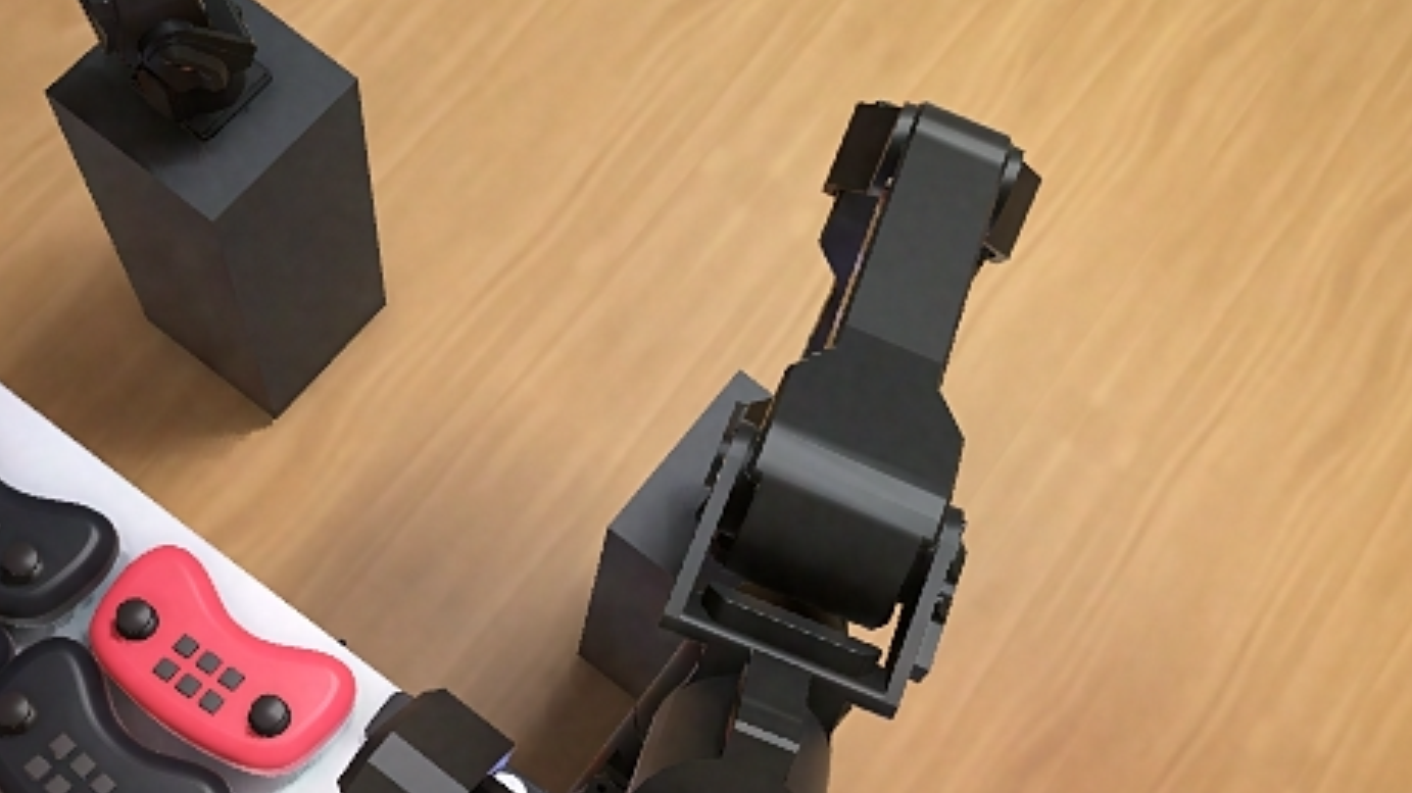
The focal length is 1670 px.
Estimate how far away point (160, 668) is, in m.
0.940
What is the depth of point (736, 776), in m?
0.450
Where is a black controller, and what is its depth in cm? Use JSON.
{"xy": [41, 760], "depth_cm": 91.8}
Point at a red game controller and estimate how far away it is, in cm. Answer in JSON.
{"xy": [228, 681], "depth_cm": 94.5}
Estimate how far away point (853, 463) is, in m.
0.501
